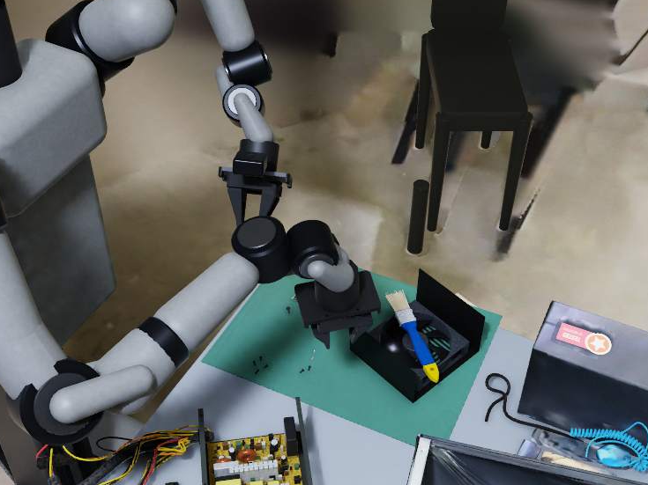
### Depth reading at the dark grey box at (621, 372) (feet)? Digits only.
4.1

### Depth reading at the spot at (127, 53) (feet)? Digits only.
3.8

### Depth reading at the dark cable at (532, 424) (feet)? Digits only.
4.5

